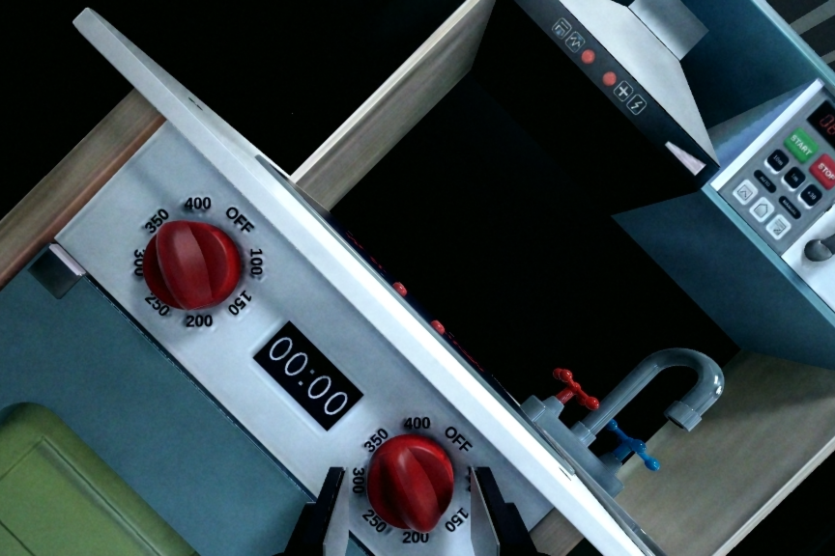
Your fingertips get to the spot at (189,425) if you move the hand 10 cm left, 3 cm up and 1 cm forward.
Measured from the fingertips, the faucet at (613,403) is 30 cm away.
Centering the claw on the spot at (758,251) means moving it 30 cm right and 11 cm up.
The side offset from the fingertips to the red tap handle at (562,398) works out to 17 cm right.
Seen from the wrist camera, the blue tap handle at (641,448) is offset from the fingertips by 23 cm right.
